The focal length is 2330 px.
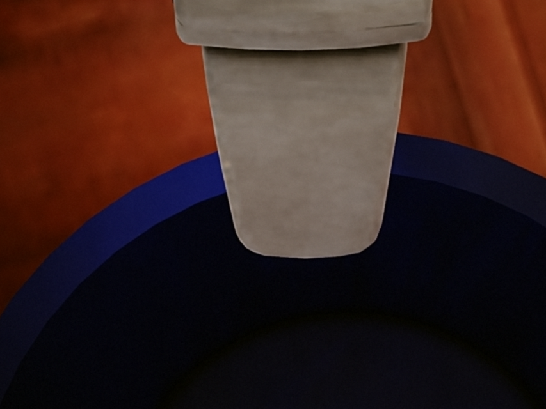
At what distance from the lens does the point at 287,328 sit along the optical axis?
33.73 inches

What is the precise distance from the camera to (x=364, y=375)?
2.798ft

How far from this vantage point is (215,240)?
0.789 m

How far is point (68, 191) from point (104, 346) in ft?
0.314

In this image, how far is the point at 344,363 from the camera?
0.854 m

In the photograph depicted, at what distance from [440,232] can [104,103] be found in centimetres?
15.7

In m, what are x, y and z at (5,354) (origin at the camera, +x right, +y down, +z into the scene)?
(-0.087, 0.049, 0.757)

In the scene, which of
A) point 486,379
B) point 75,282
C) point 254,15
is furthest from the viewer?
point 486,379

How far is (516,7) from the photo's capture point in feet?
2.886

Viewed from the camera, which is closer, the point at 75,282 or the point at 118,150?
the point at 75,282

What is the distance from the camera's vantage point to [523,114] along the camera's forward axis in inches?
34.35

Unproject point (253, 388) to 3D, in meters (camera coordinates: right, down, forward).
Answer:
(-0.007, 0.067, 0.853)

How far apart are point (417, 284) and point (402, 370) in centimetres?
4.0

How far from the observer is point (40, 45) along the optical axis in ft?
2.900

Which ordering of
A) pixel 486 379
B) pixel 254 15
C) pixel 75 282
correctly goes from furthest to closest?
pixel 486 379 > pixel 75 282 > pixel 254 15

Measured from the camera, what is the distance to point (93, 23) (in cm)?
88.5

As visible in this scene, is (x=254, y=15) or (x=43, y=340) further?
(x=43, y=340)

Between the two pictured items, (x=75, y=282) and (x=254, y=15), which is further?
(x=75, y=282)

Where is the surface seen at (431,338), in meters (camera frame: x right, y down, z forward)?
(0.058, 0.049, 0.854)

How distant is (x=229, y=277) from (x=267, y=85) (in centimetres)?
23.6

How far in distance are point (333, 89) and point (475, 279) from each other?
23.8 centimetres

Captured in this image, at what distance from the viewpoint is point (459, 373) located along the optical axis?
85.2 cm

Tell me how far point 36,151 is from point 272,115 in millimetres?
303
